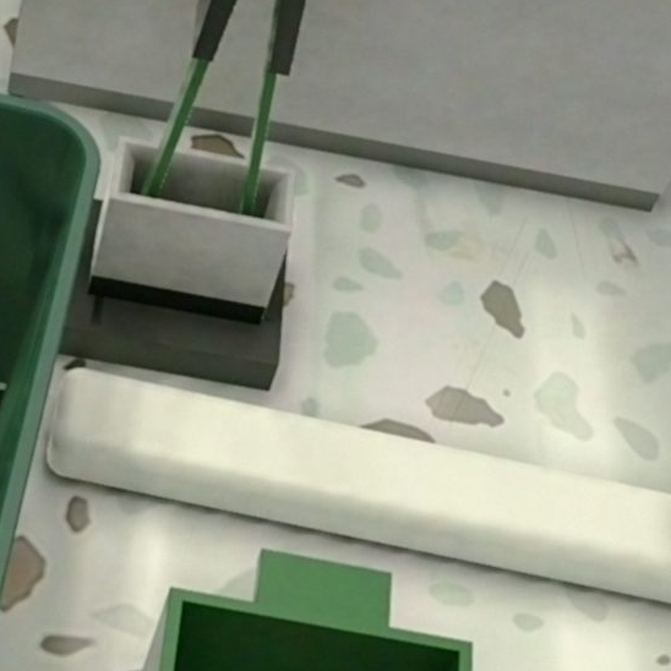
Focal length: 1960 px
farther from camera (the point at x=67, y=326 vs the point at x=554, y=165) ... point at x=554, y=165
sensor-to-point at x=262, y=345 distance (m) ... 0.510
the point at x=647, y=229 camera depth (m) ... 0.590
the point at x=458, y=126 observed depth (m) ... 0.567
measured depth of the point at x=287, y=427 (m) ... 0.489
